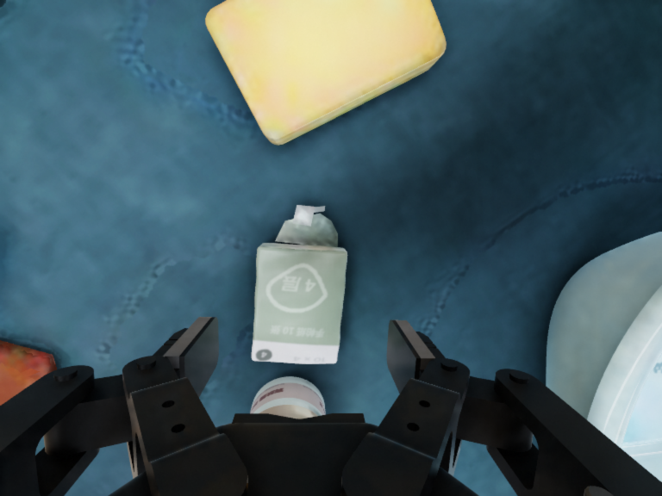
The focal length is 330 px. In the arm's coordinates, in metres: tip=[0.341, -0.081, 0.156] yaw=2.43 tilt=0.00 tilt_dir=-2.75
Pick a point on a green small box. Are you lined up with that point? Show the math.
Green small box: pixel (307, 311)
Going straight down, the gripper lands at: (306, 295)
Error right in the picture ≈ 0.001 m
Error up in the picture ≈ -0.011 m
Picture right, in the arm's axes = (cos(yaw), sin(yaw)) = (cos(2.43), sin(2.43)) = (-0.757, 0.653)
Picture up, in the arm's axes = (-sin(yaw), cos(yaw)) = (-0.653, -0.757)
Move = error right × picture right + error up × picture up = 0.001 × (-0.757, 0.653) + (-0.011) × (-0.653, -0.757) = (0.006, 0.009) m
New position = tip + move = (0.341, -0.081) + (0.006, 0.009) = (0.347, -0.072) m
Distance to move = √(0.006² + 0.009²) = 0.011 m
Lined up (within 0.02 m)? 0.011 < 0.02, so yes
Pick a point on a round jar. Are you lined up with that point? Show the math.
Round jar: pixel (278, 387)
Going straight down, the gripper lands at: (306, 295)
Error right in the picture ≈ -0.016 m
Error up in the picture ≈ -0.067 m
Picture right, in the arm's axes = (cos(yaw), sin(yaw)) = (cos(2.43), sin(2.43)) = (-0.757, 0.653)
Picture up, in the arm's axes = (-sin(yaw), cos(yaw)) = (-0.653, -0.757)
Move = error right × picture right + error up × picture up = -0.016 × (-0.757, 0.653) + (-0.067) × (-0.653, -0.757) = (0.056, 0.040) m
New position = tip + move = (0.341, -0.081) + (0.056, 0.040) = (0.397, -0.041) m
Distance to move = √(0.056² + 0.040²) = 0.069 m
Lined up (within 0.02 m)? 0.069 ≥ 0.02, so no
